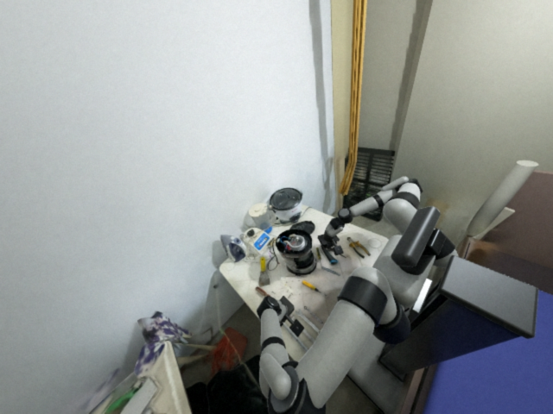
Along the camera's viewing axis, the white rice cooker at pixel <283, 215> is 123.3 centimetres out.
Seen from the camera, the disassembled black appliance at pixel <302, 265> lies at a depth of 95.4 centimetres.
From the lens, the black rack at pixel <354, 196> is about 209.4 centimetres away.
